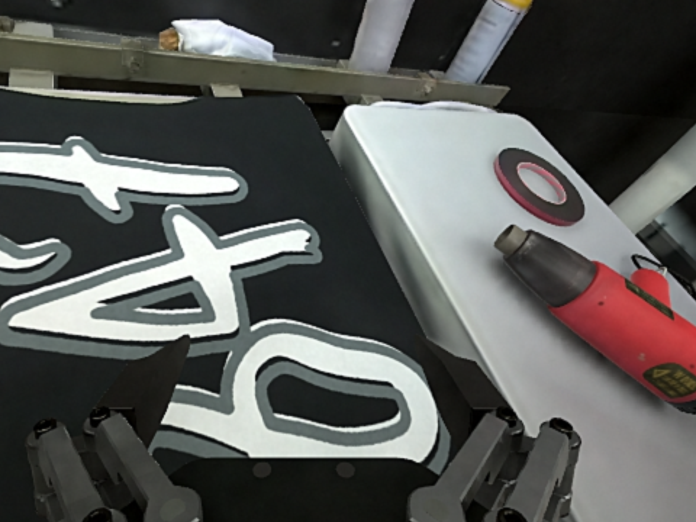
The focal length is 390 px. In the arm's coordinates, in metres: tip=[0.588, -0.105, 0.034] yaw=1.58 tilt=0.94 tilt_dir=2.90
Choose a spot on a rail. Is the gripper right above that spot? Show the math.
Rail: at (94, 64)
Where the gripper would land: (246, 390)
Offset right in the image: about -0.204 m
Offset up in the image: about 0.330 m
Image right, in the arm's axes = (cos(yaw), sin(yaw)) = (cos(1.58), sin(1.58)) = (-0.009, 1.000)
Image up, in the arm's axes = (-sin(yaw), cos(yaw)) = (-1.000, -0.009)
Move = offset right * image right + offset up * image up = -0.204 * (-0.009, 1.000) + 0.330 * (-1.000, -0.009) = (-0.328, -0.207) m
New position = tip + move = (0.588, -0.105) + (-0.328, -0.207) = (0.260, -0.312) m
Distance to move = sqrt((-0.328)^2 + (-0.207)^2) = 0.388 m
Lined up (within 0.02 m)? 0.388 >= 0.02, so no
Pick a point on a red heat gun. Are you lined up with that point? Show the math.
Red heat gun: at (561, 280)
Where the gripper would land: (246, 390)
Offset right in the image: about 0.292 m
Offset up in the image: about 0.115 m
Image right, in the arm's axes = (cos(yaw), sin(yaw)) = (cos(1.58), sin(1.58)) = (-0.009, 1.000)
Image up, in the arm's axes = (-sin(yaw), cos(yaw)) = (-1.000, -0.009)
Move = offset right * image right + offset up * image up = 0.292 * (-0.009, 1.000) + 0.115 * (-1.000, -0.009) = (-0.118, 0.291) m
New position = tip + move = (0.588, -0.105) + (-0.118, 0.291) = (0.470, 0.186) m
Distance to move = sqrt((-0.118)^2 + 0.291^2) = 0.314 m
Lined up (within 0.02 m)? 0.314 >= 0.02, so no
